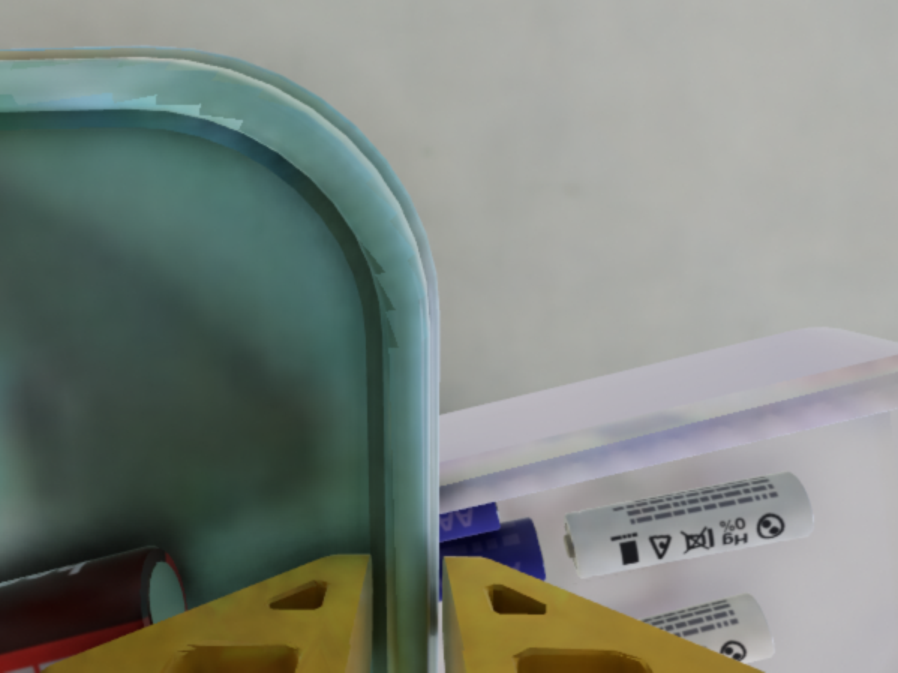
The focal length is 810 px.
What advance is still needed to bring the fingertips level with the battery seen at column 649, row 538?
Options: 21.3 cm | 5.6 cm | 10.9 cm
5.6 cm
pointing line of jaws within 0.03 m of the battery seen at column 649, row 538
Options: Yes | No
No
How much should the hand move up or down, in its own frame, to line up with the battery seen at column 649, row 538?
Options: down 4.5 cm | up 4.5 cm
down 4.5 cm
